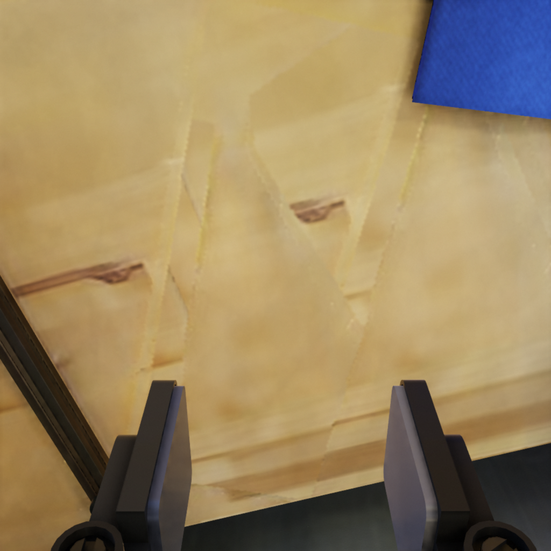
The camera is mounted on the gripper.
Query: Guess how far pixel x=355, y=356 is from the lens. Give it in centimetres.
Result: Roughly 44.8 centimetres from the viewpoint.
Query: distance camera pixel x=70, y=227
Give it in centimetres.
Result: 39.8 centimetres.
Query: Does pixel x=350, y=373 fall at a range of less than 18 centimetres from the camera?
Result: No.
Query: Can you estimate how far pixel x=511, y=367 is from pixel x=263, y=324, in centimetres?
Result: About 18.3 centimetres.
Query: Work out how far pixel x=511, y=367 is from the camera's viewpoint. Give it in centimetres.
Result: About 45.5 centimetres.
